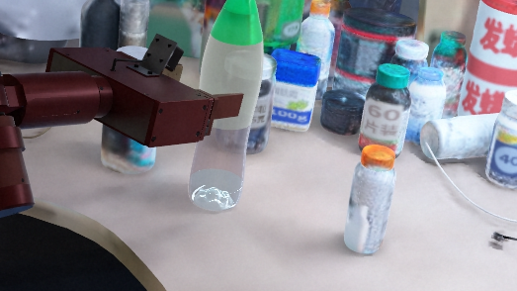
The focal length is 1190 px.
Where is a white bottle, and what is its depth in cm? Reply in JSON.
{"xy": [367, 206], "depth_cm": 118.9}
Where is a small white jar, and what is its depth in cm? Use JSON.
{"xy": [512, 164], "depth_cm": 138.5}
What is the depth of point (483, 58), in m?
1.51
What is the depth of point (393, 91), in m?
1.39
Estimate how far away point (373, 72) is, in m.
1.53
